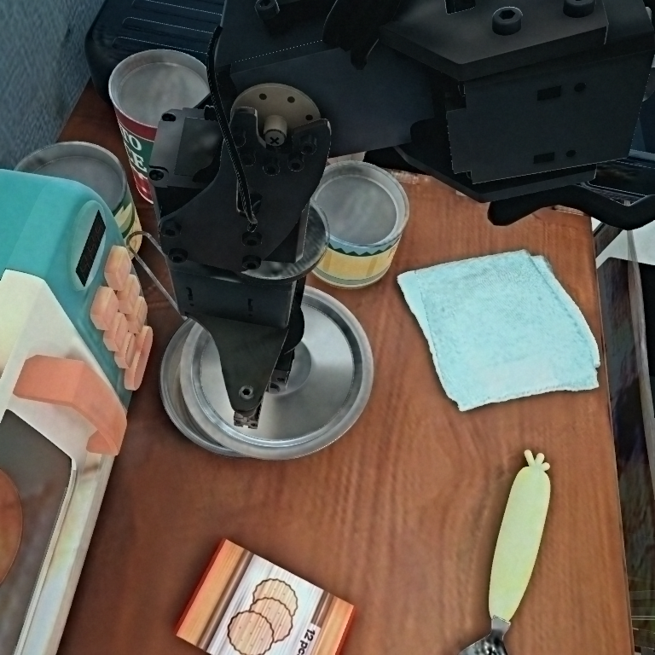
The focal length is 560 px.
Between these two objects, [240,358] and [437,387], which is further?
[437,387]

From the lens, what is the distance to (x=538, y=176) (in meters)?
0.118

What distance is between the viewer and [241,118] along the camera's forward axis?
4.77 inches

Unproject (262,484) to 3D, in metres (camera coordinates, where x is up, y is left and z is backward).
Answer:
(-0.089, 0.037, -0.315)

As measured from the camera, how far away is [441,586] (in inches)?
11.87

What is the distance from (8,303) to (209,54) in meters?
0.121

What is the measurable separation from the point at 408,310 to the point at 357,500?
5.19 inches

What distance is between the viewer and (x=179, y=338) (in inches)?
12.58

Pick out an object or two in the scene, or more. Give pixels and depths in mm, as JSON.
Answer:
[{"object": "light teal cloth", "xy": [481, 357], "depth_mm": 362}, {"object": "yellow green handled utensil", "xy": [524, 498], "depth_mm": 309}]

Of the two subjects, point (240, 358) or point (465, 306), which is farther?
point (465, 306)

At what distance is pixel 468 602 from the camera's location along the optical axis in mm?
299

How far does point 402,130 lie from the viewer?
0.423 ft

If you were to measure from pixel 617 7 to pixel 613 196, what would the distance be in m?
0.350

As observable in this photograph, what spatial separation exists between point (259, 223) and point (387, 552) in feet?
0.729

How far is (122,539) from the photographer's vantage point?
0.294m

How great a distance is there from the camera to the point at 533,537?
0.299 meters

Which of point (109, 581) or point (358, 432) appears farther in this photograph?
point (358, 432)

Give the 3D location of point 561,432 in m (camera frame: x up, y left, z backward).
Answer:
(-0.067, -0.148, -0.351)
